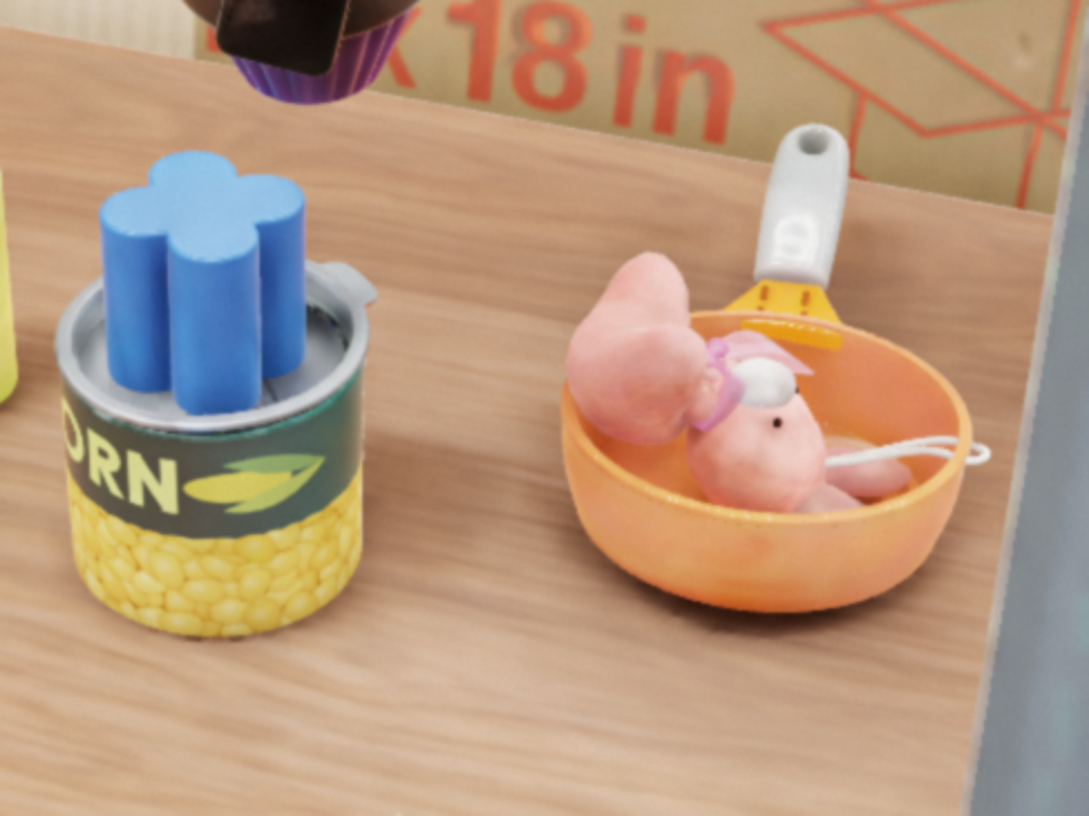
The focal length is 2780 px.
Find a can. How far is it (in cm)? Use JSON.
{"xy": [347, 349], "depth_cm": 57.9}
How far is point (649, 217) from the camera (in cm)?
72.8
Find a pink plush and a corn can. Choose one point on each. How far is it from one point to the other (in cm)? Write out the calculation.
Pink plush: pixel (786, 463), depth ≈ 60.1 cm
Corn can: pixel (240, 535), depth ≈ 57.6 cm
Gap in the image plane ≈ 11.7 cm
Depth gap = 60.1 - 57.6 = 2.5 cm
Straight-line distance = √(gap in the image plane² + depth gap²) = √(11.7² + 2.5²) = 12.0 cm
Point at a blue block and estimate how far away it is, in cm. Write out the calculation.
Position in the image: (213, 285)
Edge pixels: (103, 283), (305, 283)
Size in the image = 305 - 103 = 202 px
Physical size ≈ 4.2 cm
Depth = focal length · physical size / size in the image = 2780 · 4.2 / 202 = 57.8 cm
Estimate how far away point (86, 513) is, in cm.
59.0
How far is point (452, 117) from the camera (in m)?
0.77
